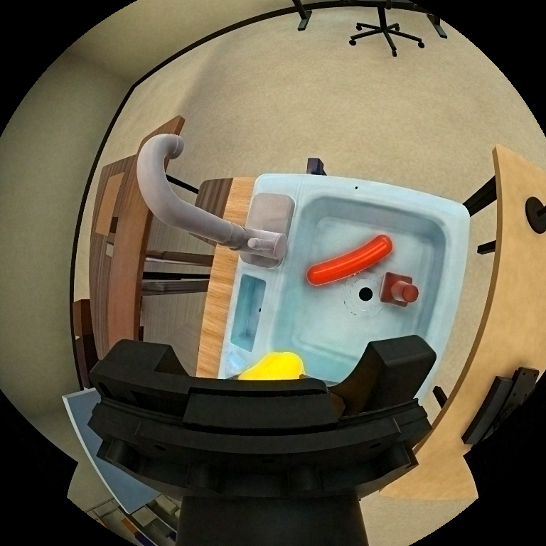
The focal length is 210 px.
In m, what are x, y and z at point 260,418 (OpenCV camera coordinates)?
(-0.002, 0.027, 0.032)

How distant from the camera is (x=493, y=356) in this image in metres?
0.20

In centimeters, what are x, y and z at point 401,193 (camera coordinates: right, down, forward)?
(13.8, -8.5, 18.6)

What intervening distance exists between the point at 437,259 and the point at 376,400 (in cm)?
22.8

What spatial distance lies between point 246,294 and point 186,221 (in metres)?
0.16

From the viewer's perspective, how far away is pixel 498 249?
209 millimetres

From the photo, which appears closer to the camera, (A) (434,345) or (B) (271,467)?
(B) (271,467)

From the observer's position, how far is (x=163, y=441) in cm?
2.4

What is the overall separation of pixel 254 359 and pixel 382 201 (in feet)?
0.78

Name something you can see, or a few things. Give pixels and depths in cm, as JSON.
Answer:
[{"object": "grey toy faucet knob", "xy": [257, 245], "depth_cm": 16.0}, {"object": "grey toy faucet spout", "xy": [158, 193], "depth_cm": 11.2}, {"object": "red orange toy sausage", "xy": [351, 264], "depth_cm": 23.4}, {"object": "brown bottle", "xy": [396, 292], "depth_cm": 16.3}]

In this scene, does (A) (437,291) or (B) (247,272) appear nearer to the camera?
(A) (437,291)

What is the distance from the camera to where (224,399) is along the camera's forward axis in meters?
0.04

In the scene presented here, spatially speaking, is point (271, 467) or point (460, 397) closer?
point (271, 467)

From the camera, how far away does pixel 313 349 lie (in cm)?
27.5

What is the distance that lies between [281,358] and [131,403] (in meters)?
0.13

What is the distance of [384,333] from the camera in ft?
0.78

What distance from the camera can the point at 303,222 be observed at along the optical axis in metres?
0.25

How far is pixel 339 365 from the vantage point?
248 millimetres
